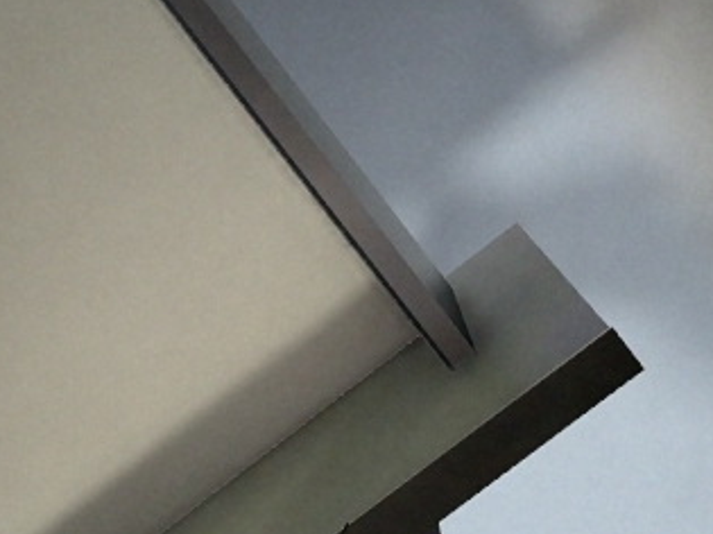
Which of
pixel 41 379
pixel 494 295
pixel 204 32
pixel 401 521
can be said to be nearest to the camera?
pixel 401 521

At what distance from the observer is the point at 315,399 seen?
0.511 m

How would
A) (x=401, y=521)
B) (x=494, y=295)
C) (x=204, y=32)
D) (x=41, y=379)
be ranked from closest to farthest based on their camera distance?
(x=401, y=521)
(x=204, y=32)
(x=494, y=295)
(x=41, y=379)

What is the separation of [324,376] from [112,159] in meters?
0.147

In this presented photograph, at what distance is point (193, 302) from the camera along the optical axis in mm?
500

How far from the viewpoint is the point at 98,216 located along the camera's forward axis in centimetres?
49.1

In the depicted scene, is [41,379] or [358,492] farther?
[41,379]

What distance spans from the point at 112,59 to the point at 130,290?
0.110 meters

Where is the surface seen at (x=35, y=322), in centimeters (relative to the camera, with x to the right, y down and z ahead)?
(-15.5, 2.6, 50.2)

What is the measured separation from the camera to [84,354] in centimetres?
50.5

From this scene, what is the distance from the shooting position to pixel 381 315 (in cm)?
50.2

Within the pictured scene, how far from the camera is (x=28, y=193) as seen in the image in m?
0.489

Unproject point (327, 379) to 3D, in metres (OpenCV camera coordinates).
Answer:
(-0.014, 0.055, 0.508)

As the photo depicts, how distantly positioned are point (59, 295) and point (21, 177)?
59mm

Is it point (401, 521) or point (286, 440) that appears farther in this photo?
point (286, 440)

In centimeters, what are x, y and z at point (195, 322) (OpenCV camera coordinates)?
(-7.8, 2.7, 50.2)

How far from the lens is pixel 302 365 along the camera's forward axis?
50.7cm

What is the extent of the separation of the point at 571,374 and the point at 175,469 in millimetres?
240

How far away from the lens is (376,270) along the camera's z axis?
0.416m

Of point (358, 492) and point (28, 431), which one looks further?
point (28, 431)

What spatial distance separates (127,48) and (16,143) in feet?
0.227

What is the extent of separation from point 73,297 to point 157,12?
0.142 metres

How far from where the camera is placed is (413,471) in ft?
1.203
